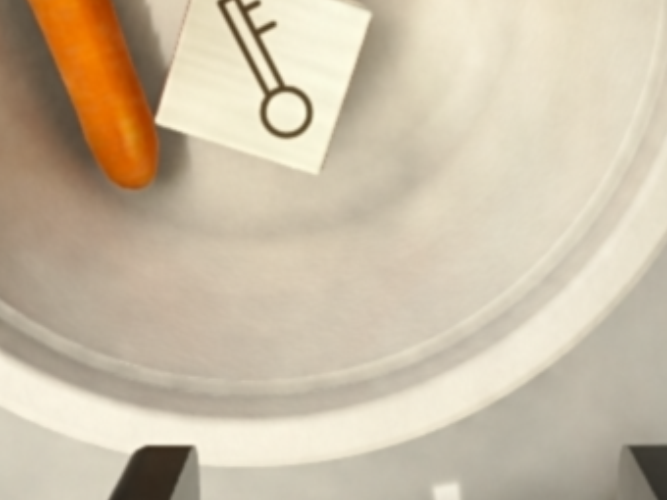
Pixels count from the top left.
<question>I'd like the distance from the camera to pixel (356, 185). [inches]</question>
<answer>9.3 inches</answer>
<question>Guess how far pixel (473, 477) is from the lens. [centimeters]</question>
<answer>25.7 centimeters</answer>
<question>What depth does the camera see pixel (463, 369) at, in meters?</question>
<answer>0.190 meters</answer>
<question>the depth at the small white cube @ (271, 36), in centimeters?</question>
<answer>19.8 centimeters</answer>
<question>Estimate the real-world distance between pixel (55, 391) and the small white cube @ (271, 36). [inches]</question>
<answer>2.7 inches</answer>
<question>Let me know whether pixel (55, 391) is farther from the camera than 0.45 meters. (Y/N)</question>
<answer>N</answer>
